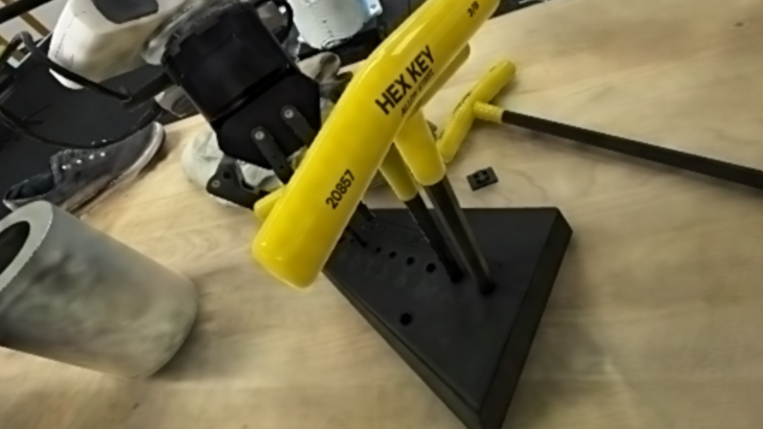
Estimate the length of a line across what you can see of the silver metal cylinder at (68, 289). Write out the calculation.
True size: about 10.6 cm
Opposite edges: (50, 359), (86, 222)
Apparent size = sqrt((86 - 50)^2 + (359 - 222)^2) = 142 px
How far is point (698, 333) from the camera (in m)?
0.22
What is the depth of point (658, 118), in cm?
31.3
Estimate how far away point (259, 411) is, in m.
0.30
